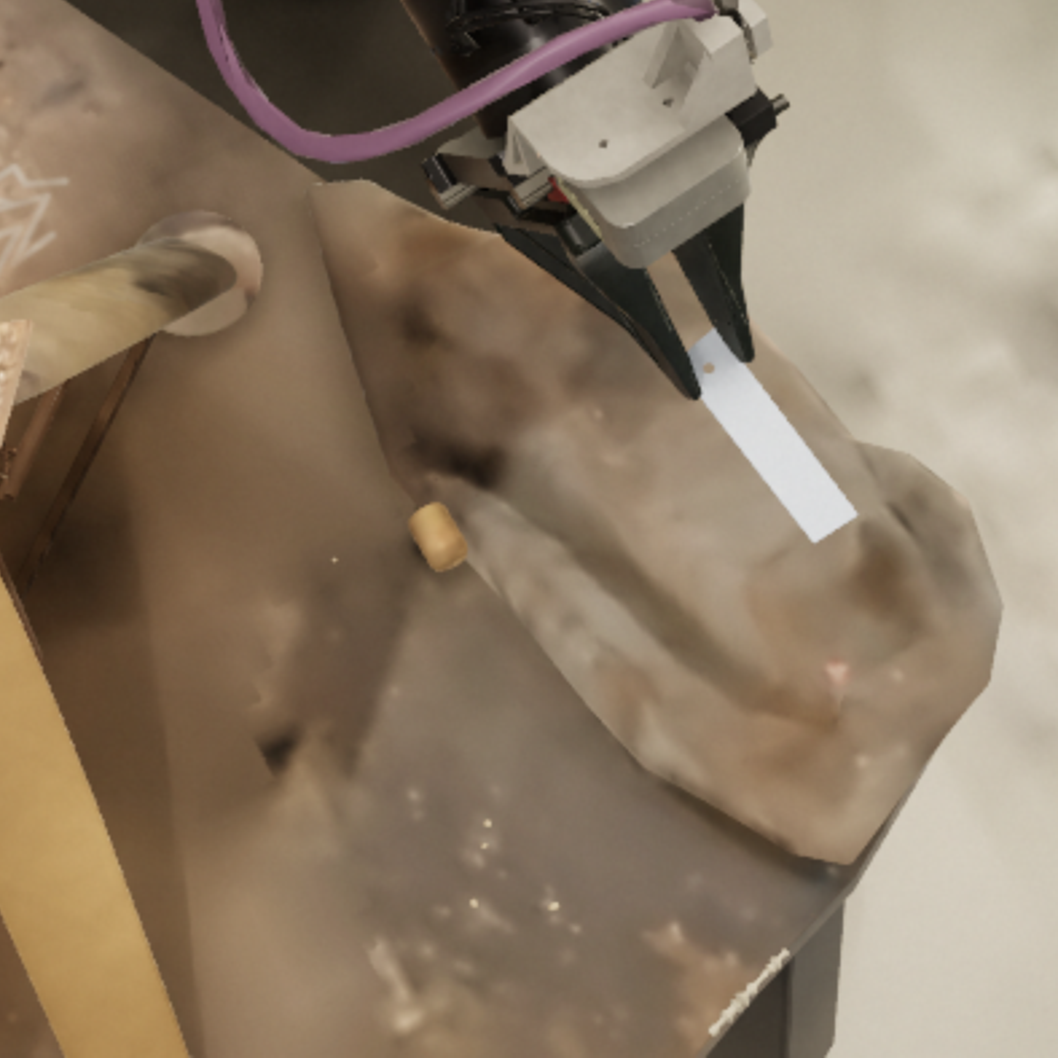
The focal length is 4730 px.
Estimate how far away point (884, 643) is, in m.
1.398
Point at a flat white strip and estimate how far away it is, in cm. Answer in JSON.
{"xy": [723, 398], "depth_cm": 137.0}
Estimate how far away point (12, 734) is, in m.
1.272
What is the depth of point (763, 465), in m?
1.362
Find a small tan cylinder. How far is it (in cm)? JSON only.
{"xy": [433, 524], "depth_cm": 141.7}
